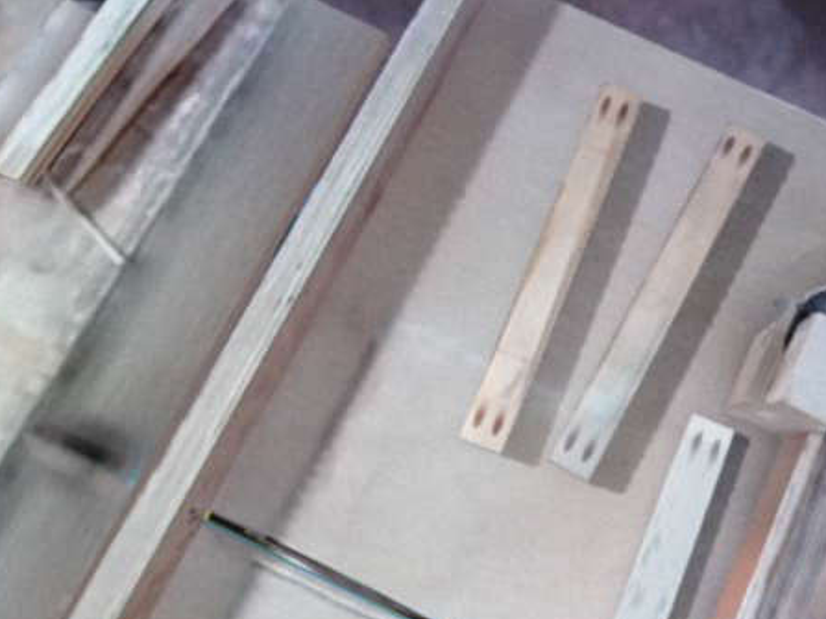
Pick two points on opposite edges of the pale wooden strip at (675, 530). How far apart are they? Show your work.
Real span: about 4.6 cm
Edge pixels: (650, 521), (696, 538)
Span in the image = sqrt((696 - 650)^2 + (538 - 521)^2) = 49 px
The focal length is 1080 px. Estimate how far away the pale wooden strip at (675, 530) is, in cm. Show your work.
Depth = focal length * real span / span in the image = 1080 * 4.6 / 49 = 101.4 cm
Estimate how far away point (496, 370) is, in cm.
102.8
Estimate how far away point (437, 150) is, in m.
1.132
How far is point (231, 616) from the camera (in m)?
0.992
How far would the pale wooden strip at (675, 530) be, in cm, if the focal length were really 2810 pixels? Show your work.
Depth = focal length * real span / span in the image = 2810 * 4.6 / 49 = 263.8 cm
